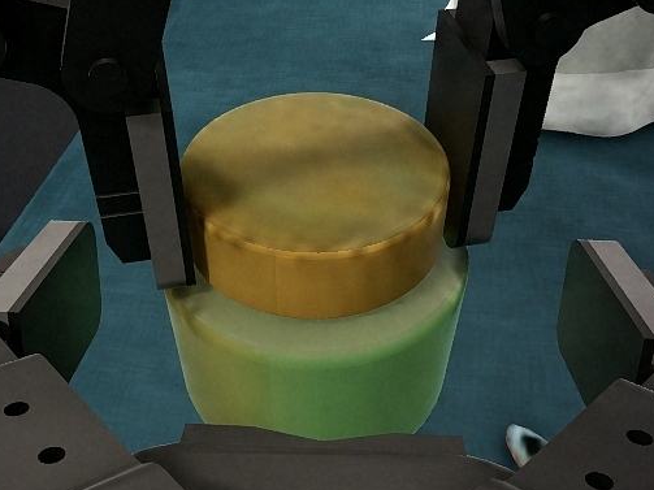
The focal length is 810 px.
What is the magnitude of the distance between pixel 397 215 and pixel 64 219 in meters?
0.247

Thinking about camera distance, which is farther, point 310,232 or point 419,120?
point 419,120

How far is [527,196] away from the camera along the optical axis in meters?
0.358

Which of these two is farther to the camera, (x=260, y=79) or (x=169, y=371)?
(x=260, y=79)

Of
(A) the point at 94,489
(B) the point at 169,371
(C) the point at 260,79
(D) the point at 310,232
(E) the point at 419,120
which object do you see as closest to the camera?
(A) the point at 94,489

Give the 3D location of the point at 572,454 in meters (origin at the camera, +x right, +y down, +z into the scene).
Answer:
(0.023, 0.020, 0.078)

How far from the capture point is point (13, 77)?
110 millimetres

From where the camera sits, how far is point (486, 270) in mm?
323

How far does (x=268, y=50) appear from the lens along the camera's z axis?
0.453m

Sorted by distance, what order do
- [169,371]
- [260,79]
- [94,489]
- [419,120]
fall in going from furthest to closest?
[260,79], [419,120], [169,371], [94,489]

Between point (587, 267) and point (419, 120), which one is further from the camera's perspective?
point (419, 120)

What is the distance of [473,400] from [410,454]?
0.645ft

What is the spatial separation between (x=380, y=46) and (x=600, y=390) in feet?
1.166

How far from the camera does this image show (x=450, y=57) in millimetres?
136

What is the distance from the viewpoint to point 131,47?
106 mm

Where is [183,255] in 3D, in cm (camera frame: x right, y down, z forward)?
(-2.3, 0.2, 13.3)

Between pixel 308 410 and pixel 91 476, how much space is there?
0.237ft

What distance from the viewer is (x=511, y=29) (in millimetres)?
117

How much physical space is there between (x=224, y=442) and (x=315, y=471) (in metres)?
0.011

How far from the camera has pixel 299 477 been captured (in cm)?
8.2

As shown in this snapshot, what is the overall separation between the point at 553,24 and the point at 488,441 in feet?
0.581

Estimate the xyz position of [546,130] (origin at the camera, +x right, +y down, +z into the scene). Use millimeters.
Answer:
(106, -55, 396)

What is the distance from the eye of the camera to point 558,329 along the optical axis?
0.151 metres
